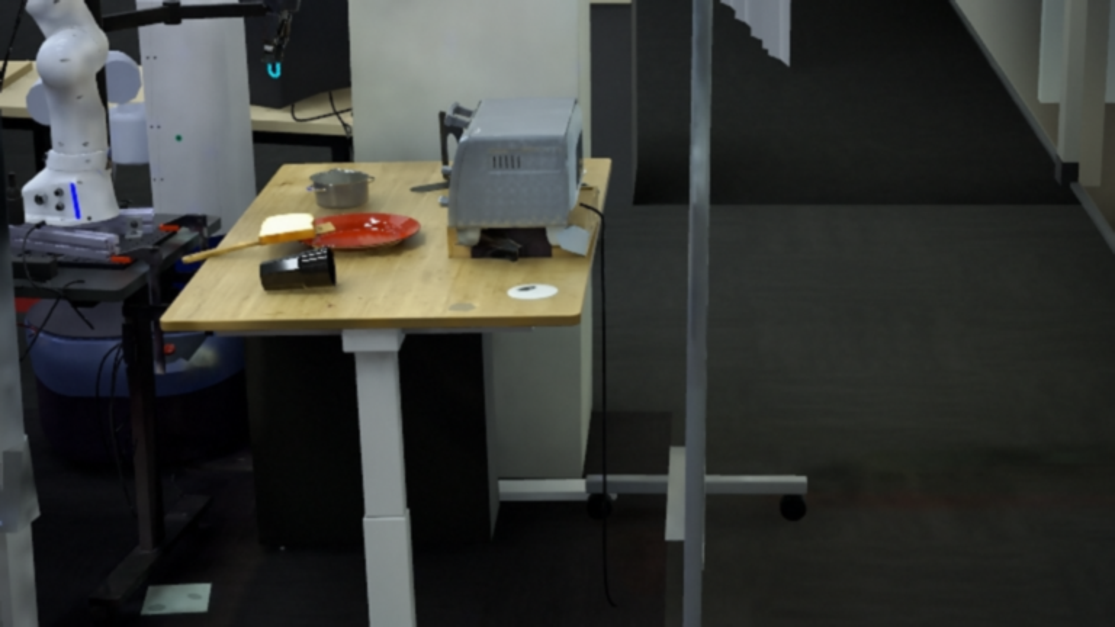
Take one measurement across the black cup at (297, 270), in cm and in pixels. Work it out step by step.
Real size ≈ 14.3 cm
Edges: (260, 275), (335, 266)
Apparent size = √((335 − 260)² + (275 − 266)²) = 76 px
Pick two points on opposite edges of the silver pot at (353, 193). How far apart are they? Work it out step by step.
Real size ≈ 12.7 cm
Edges: (307, 190), (368, 190)
Apparent size = 368 − 307 = 61 px
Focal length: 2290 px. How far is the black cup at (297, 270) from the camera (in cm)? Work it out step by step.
Depth = focal length × real size ÷ apparent size = 2290 × 14.3 ÷ 76 = 430.9 cm
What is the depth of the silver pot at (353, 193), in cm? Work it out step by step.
Depth = focal length × real size ÷ apparent size = 2290 × 12.7 ÷ 61 = 476.8 cm
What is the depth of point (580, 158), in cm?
445.1
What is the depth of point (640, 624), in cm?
466.9
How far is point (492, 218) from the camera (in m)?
4.301
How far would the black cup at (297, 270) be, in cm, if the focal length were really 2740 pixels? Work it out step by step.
Depth = focal length × real size ÷ apparent size = 2740 × 14.3 ÷ 76 = 515.6 cm
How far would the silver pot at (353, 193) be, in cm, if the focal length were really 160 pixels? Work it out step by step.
Depth = focal length × real size ÷ apparent size = 160 × 12.7 ÷ 61 = 33.3 cm
